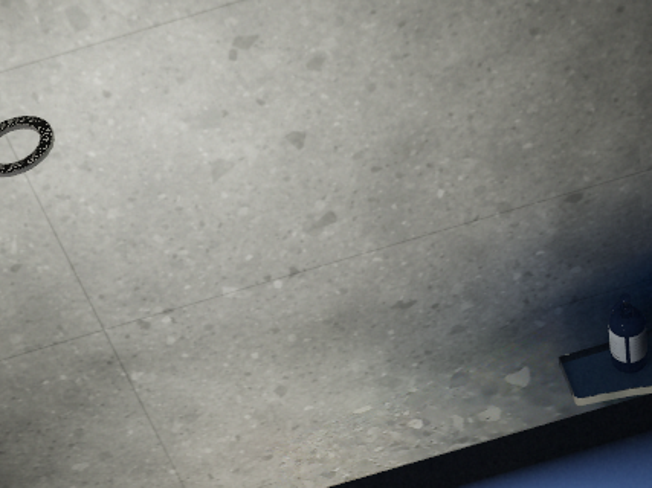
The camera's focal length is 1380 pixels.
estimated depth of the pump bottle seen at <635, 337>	268 centimetres.
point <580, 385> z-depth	277 centimetres.
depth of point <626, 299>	264 centimetres.
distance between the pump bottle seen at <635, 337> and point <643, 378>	12 centimetres.
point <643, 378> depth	275 centimetres.
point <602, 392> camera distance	275 centimetres.
